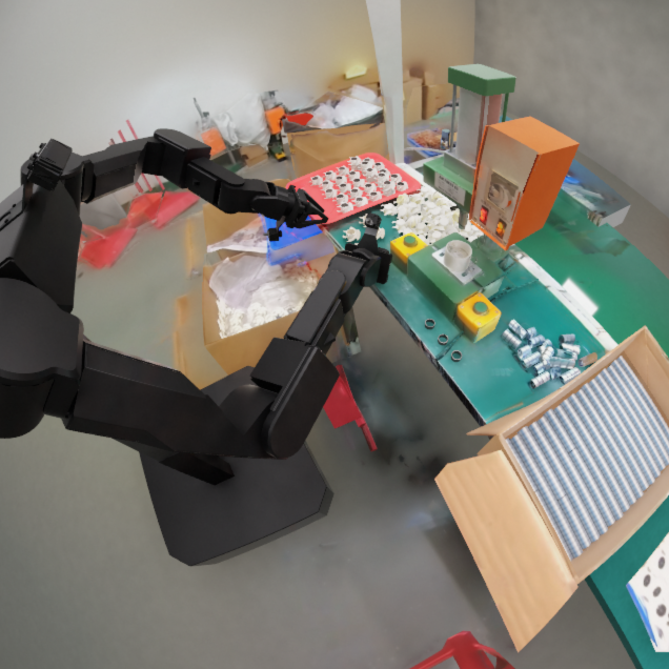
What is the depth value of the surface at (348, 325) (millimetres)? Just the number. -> 1372
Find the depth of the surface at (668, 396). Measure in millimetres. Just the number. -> 455
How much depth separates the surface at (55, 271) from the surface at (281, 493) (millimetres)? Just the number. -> 712
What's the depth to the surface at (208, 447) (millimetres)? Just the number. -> 386
